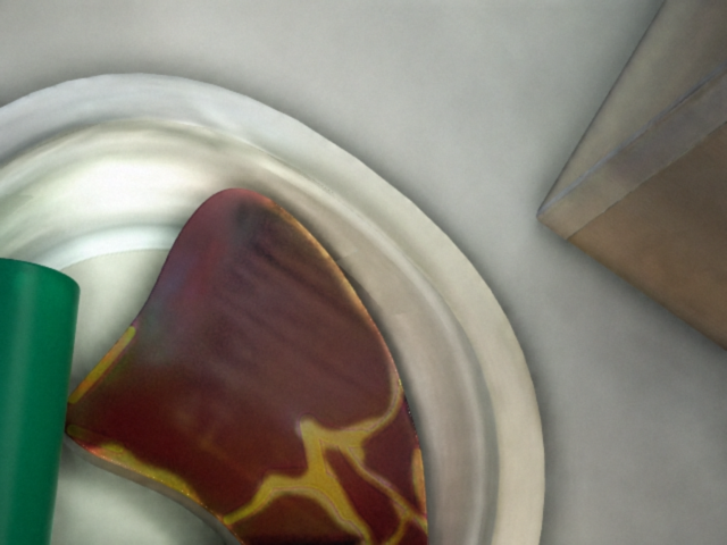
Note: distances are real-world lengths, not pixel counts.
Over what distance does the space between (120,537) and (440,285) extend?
0.085 m

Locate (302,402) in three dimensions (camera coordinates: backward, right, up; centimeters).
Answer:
(-38.3, -1.2, -2.6)

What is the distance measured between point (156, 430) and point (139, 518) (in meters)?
0.019

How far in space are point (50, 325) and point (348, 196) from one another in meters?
0.074

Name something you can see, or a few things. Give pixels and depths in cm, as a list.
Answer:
- toy steak (224, 350): 38.2 cm

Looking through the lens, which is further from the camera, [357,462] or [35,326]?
[357,462]

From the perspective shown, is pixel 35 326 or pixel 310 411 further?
pixel 310 411

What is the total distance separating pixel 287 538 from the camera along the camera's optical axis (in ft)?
1.230

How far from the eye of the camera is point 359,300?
391 millimetres

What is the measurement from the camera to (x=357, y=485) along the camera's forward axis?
381 millimetres

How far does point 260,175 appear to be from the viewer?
39.8 cm

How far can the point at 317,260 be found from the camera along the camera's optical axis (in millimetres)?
391

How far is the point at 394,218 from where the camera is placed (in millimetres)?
401

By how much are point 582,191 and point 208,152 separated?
8.0cm

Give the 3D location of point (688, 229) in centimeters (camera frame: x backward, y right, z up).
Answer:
(-39.5, 6.8, 0.9)

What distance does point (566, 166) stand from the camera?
0.429m

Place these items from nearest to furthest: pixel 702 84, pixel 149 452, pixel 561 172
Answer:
pixel 702 84 < pixel 149 452 < pixel 561 172

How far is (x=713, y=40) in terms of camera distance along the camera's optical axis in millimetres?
364
